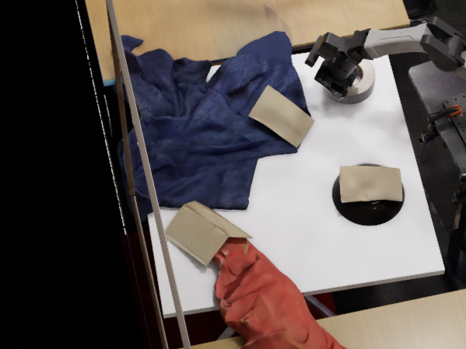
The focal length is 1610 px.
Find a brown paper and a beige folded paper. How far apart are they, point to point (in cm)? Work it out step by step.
Brown paper: pixel (385, 179), depth ≈ 436.1 cm
Beige folded paper: pixel (205, 227), depth ≈ 431.7 cm
Gap in the image plane ≈ 50.3 cm
Depth gap = 436.1 - 431.7 = 4.4 cm
Straight-line distance = √(gap in the image plane² + depth gap²) = √(50.3² + 4.4²) = 50.5 cm
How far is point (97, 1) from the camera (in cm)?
474.0
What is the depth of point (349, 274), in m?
4.286
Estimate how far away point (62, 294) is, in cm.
506.5
